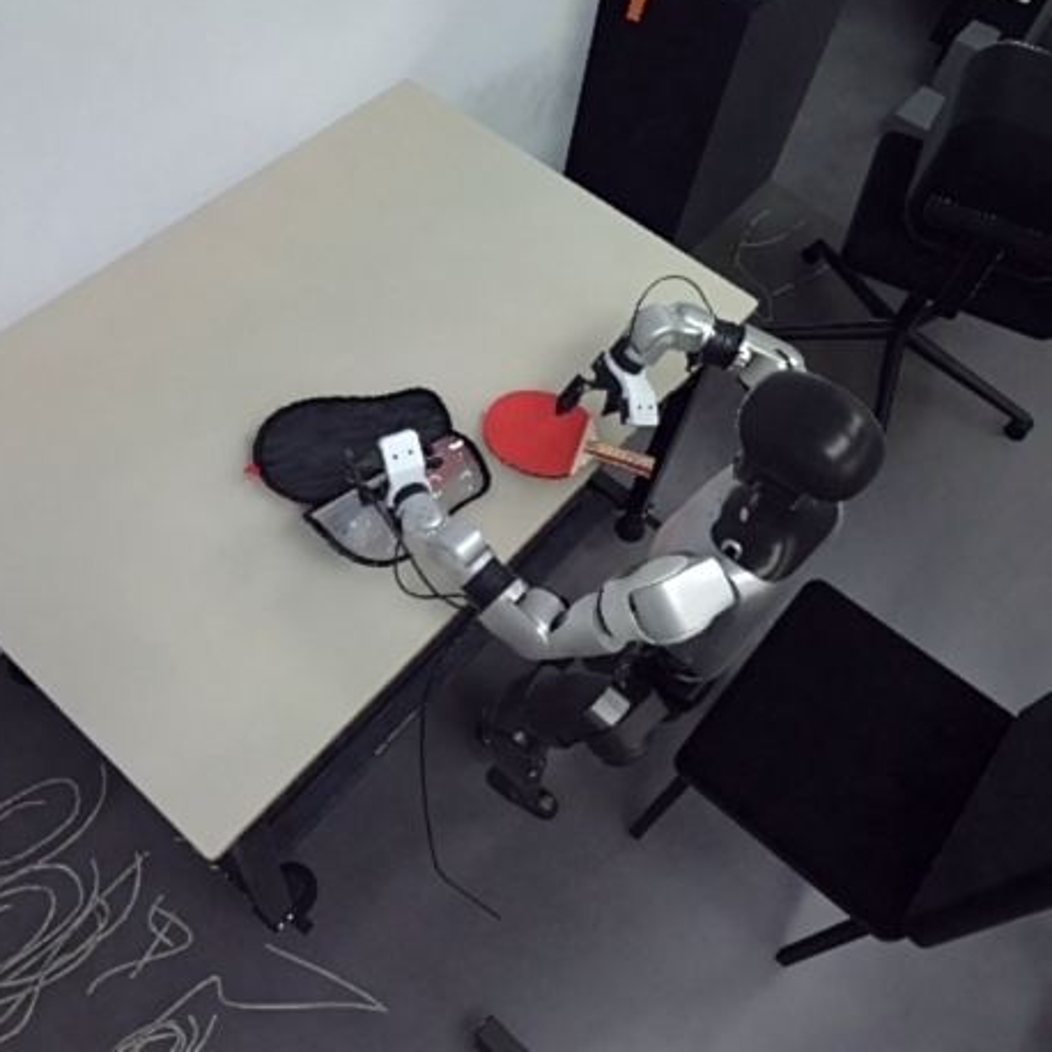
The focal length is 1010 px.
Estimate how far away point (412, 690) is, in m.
2.000
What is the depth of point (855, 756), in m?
1.545
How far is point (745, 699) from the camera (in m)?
1.582
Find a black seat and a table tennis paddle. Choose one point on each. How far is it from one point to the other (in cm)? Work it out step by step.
Black seat: pixel (846, 692), depth ≈ 160.3 cm
Table tennis paddle: pixel (513, 442), depth ≈ 145.6 cm
Gap across the image ≈ 66.5 cm
Depth gap = 160.3 − 145.6 = 14.7 cm
Total distance = √(gap across the image² + depth gap²) = √(66.5² + 14.7²) = 68.1 cm
